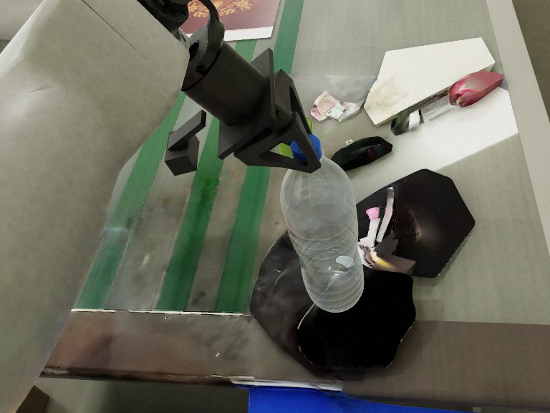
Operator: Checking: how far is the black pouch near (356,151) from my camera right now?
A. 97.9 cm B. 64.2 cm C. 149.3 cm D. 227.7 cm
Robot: A
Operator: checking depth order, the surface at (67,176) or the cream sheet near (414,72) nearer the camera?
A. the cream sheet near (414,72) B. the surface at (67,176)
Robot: B
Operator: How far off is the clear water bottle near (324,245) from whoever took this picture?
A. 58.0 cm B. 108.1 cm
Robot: A
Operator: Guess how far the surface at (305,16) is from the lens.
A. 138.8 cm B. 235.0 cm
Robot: A
